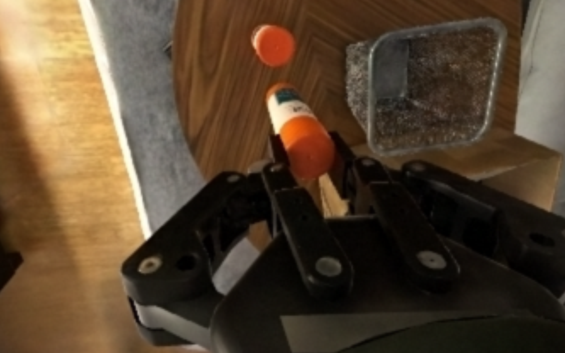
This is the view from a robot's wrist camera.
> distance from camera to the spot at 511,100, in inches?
14.6in
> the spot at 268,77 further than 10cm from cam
yes
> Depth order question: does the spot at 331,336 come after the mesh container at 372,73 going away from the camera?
no
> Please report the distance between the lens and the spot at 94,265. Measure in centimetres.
159.4cm
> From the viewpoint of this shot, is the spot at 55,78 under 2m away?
yes
